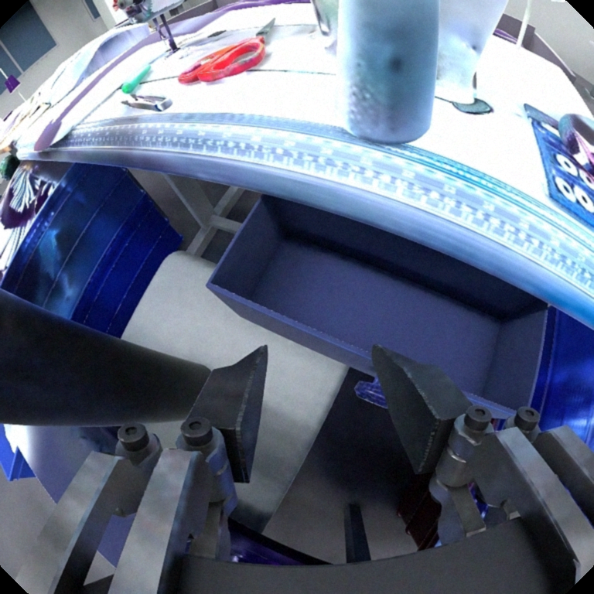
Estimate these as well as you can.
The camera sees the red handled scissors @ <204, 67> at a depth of 20 centimetres.
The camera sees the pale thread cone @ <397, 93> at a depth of 11 centimetres.
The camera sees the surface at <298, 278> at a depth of 25 centimetres.
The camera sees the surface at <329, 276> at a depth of 24 centimetres.
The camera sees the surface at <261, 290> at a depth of 25 centimetres.
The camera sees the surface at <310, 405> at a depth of 53 centimetres.
